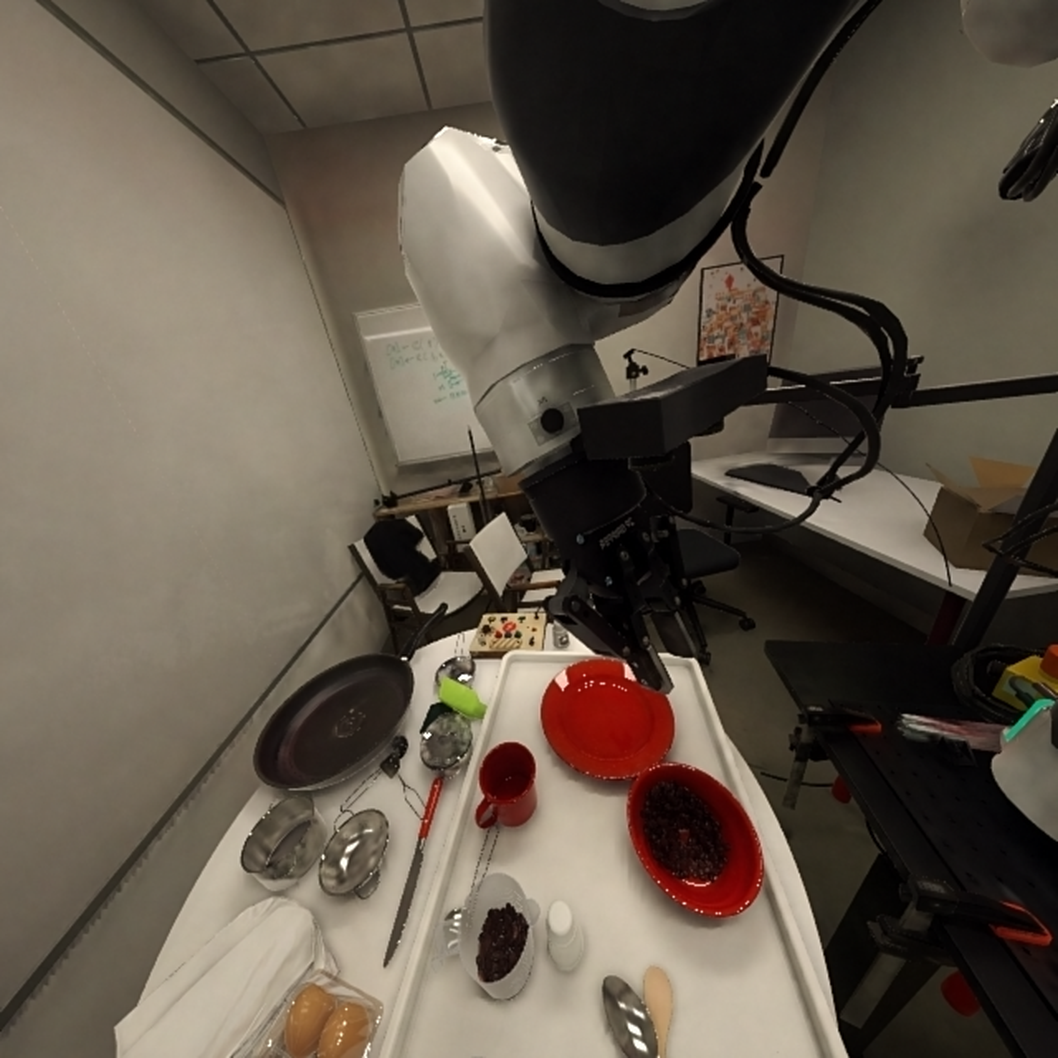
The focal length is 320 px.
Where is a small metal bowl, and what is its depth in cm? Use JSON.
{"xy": [338, 865], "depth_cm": 48.9}
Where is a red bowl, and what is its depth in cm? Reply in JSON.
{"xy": [748, 870], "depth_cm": 40.5}
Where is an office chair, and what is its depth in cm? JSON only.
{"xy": [695, 561], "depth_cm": 157.8}
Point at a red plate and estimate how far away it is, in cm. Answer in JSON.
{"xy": [625, 721], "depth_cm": 63.4}
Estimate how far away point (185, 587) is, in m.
0.90
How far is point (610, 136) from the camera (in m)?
0.09
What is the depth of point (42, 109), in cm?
75.2
